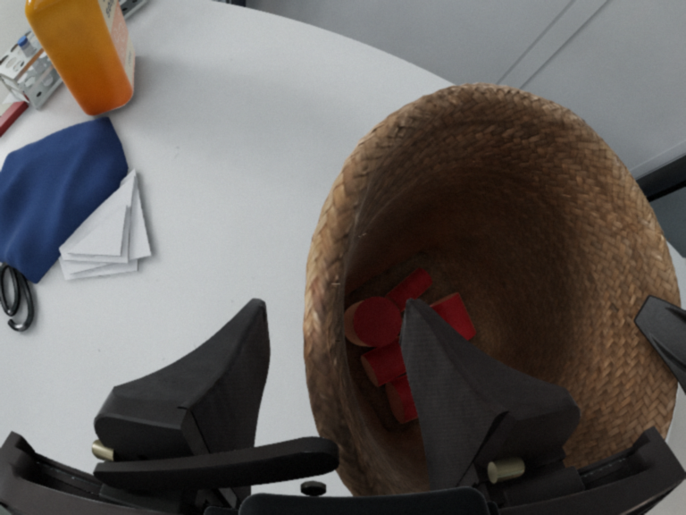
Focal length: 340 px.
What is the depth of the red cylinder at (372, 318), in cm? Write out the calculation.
Actual size: about 4.5 cm
Edges: (372, 296), (372, 346)
Size in pixels = 346 - 296 = 50 px
Depth = focal length * actual size / size in pixels = 340 * 4.5 / 50 = 30.6 cm
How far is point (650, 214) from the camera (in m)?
0.16
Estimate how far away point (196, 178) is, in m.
0.34
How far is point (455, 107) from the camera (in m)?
0.15
